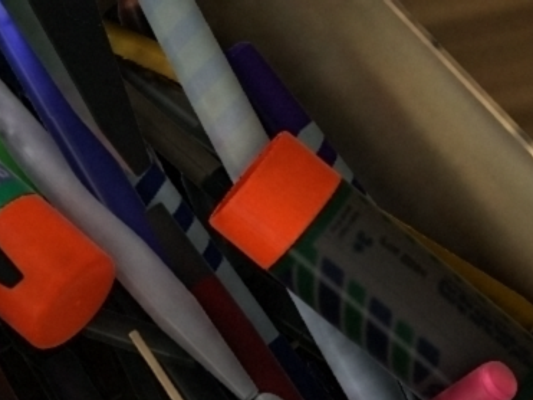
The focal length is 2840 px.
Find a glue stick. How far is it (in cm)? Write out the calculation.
Location: (440, 328)
Edges: (388, 372), (465, 279)
Apparent size = sqrt((465 - 388)**2 + (372 - 279)**2) = 121 px
Real size ~ 2.6 cm
Distance from the camera = focal length * real size / apparent size = 2840 * 2.6 / 121 = 61.0 cm
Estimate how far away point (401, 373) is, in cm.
61.0
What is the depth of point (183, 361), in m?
0.62
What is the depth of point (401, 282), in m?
0.60
